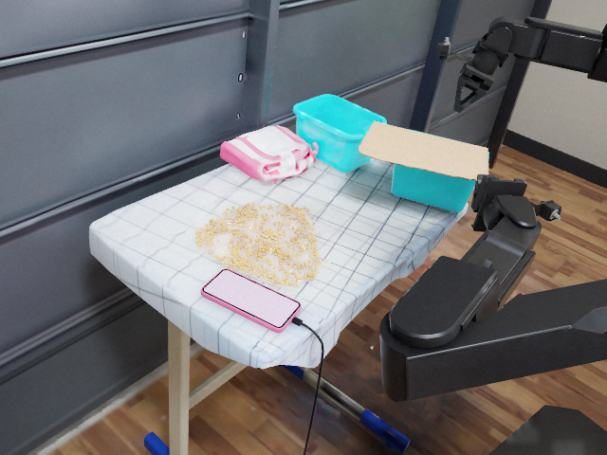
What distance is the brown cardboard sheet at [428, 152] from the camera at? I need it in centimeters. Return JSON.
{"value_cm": 114}
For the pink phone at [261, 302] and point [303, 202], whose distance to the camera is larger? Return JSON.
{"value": "point [303, 202]"}
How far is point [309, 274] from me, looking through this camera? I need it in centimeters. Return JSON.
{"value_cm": 105}
